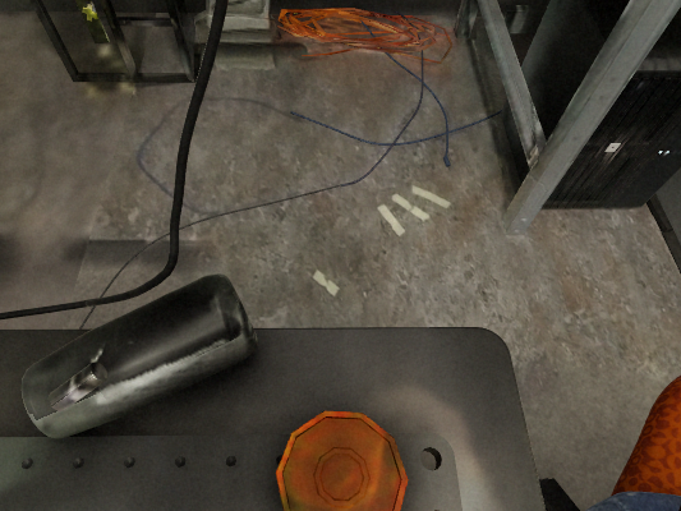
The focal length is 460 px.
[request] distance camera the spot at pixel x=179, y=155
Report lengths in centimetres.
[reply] About 21.3 cm
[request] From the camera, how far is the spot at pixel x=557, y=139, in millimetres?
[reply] About 972 mm
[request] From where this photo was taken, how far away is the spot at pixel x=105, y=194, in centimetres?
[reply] About 124.4 cm
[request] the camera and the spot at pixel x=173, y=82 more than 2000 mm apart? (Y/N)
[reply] N
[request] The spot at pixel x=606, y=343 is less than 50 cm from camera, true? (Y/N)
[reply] N
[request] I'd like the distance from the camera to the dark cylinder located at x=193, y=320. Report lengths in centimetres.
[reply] About 23.1 cm
